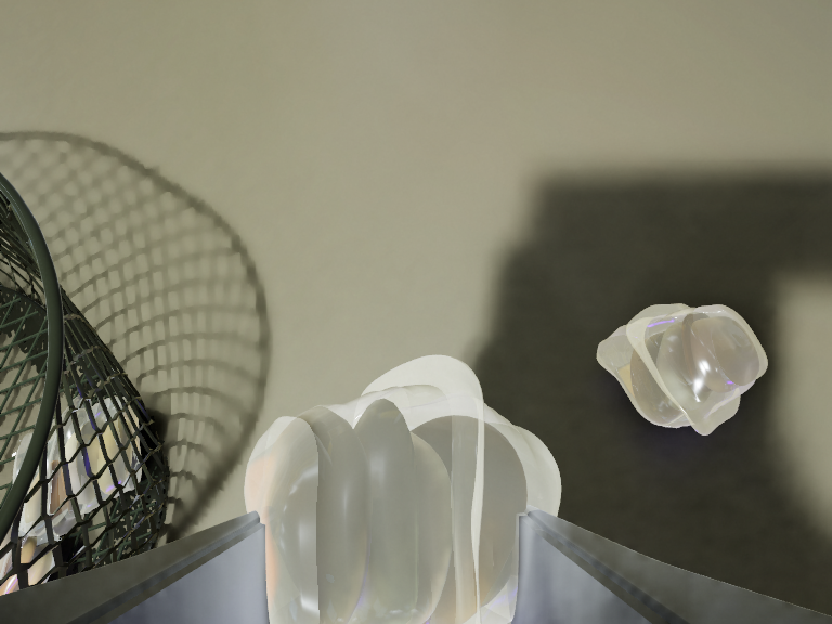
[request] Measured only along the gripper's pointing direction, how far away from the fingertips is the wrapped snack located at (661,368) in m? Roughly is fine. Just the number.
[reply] 0.10
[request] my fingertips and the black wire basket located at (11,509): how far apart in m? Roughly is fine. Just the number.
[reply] 0.09
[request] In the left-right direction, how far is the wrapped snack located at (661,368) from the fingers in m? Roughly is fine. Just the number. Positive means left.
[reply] -0.07
